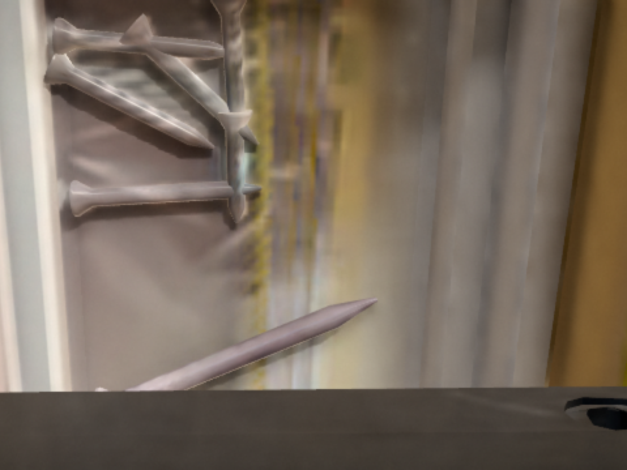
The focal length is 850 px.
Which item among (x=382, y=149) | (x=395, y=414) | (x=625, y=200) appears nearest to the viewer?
(x=395, y=414)

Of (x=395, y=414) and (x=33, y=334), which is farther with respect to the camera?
(x=33, y=334)

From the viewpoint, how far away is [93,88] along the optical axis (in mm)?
105

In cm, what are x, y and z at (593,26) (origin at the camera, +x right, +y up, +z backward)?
(3.1, 2.3, -9.5)

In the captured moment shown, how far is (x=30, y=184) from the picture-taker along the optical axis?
0.106 meters

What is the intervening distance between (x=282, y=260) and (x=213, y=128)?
21 mm

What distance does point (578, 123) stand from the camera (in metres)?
0.099

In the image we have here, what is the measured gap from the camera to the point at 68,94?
10.8 centimetres

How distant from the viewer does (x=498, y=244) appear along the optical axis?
0.109 m

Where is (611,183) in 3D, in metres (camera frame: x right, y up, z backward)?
(0.032, 0.006, -0.093)

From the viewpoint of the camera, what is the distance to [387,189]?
0.114 meters

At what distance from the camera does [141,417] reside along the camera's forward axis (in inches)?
1.01

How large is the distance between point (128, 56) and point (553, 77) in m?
0.052

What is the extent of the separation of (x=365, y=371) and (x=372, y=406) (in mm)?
97

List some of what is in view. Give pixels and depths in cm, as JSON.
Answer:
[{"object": "long screw", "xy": [295, 328], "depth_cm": 11.7}]

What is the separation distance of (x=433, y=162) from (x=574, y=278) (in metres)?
0.023

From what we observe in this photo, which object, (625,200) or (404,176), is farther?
(404,176)

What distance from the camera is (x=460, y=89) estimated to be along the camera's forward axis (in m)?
0.105
